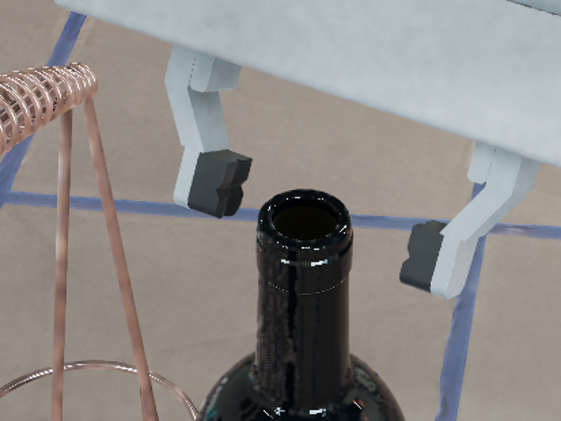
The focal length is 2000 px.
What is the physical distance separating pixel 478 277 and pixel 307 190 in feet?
1.210

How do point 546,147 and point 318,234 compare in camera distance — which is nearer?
point 546,147

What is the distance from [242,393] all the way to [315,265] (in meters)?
0.066

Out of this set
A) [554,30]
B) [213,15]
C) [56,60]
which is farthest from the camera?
[56,60]

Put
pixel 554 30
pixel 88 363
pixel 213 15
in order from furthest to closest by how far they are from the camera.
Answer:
pixel 88 363 > pixel 213 15 > pixel 554 30

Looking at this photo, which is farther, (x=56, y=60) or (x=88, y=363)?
(x=56, y=60)

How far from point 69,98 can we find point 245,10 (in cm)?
6.6

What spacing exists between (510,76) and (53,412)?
185 mm

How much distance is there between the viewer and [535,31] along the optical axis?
52.8cm

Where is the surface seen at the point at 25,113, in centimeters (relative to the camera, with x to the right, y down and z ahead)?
(-6.4, -2.4, 50.1)

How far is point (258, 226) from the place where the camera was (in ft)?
1.848

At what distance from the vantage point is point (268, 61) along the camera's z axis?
1.835 ft

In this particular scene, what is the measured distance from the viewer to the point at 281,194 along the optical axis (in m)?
0.572

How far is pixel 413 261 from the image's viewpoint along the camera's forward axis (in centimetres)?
55.7

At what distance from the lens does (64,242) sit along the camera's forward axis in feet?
1.870

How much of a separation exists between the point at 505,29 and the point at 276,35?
0.066 metres

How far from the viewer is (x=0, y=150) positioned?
0.497 m

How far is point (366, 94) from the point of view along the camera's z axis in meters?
0.549

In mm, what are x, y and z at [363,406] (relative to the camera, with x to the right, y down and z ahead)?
(25, 59, 604)

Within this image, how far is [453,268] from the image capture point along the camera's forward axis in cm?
55.3

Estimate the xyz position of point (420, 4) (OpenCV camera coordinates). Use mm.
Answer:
(38, -56, 540)

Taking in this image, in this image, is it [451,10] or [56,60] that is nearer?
[451,10]

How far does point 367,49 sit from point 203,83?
55 mm
